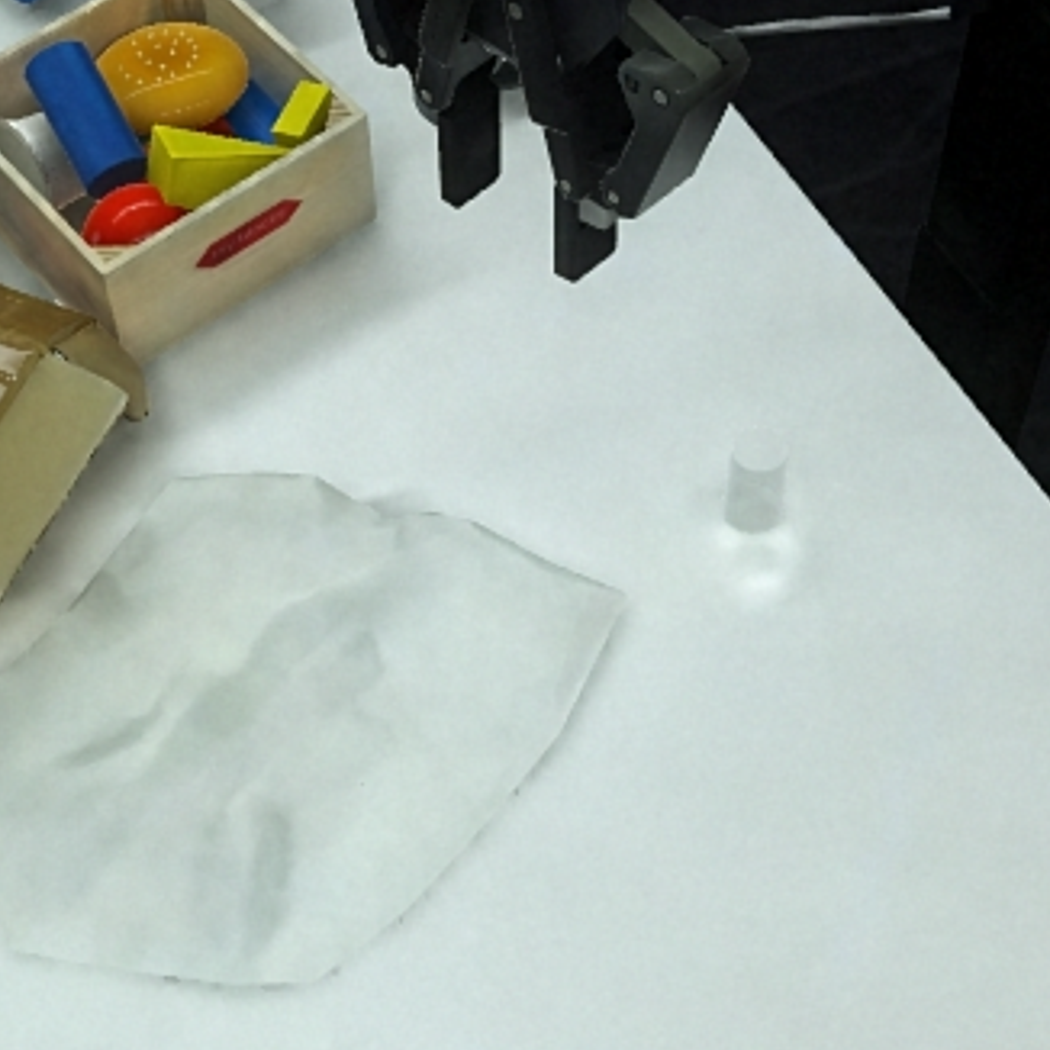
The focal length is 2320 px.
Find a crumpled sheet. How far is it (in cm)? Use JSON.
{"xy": [372, 649], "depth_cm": 86.8}
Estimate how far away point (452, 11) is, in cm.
64.3
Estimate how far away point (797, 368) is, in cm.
93.2
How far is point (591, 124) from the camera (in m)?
0.65
